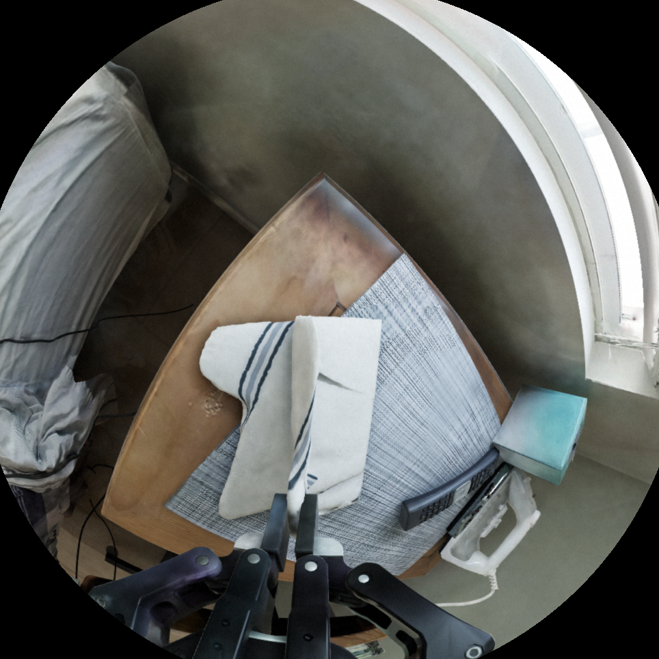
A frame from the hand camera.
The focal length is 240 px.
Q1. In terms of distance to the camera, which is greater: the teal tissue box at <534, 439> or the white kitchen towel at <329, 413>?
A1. the teal tissue box

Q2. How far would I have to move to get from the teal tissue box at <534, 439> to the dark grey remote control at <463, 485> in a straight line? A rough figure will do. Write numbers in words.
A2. thirteen centimetres

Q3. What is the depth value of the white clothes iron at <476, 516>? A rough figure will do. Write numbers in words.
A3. twenty-eight centimetres

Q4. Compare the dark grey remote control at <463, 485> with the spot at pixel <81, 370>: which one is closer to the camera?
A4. the dark grey remote control at <463, 485>

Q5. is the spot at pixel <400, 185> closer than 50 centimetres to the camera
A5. yep

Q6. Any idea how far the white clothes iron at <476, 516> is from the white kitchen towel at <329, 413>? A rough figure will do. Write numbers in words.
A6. thirty-eight centimetres

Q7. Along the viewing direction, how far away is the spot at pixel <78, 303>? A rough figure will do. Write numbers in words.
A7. twenty-five centimetres

